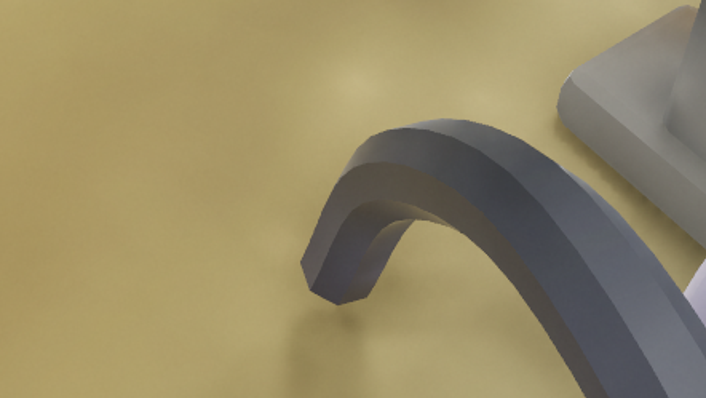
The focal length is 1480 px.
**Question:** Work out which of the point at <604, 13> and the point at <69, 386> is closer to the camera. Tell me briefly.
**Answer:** The point at <69, 386> is closer.

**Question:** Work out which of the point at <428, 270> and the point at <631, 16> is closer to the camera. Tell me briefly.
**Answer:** The point at <428, 270> is closer.

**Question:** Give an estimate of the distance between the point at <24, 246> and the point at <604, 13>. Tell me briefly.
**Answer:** 67 millimetres

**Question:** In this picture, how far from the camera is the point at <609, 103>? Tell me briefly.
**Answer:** It's 144 millimetres away.

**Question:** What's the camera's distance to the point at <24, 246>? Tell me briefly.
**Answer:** I'd estimate 136 millimetres.

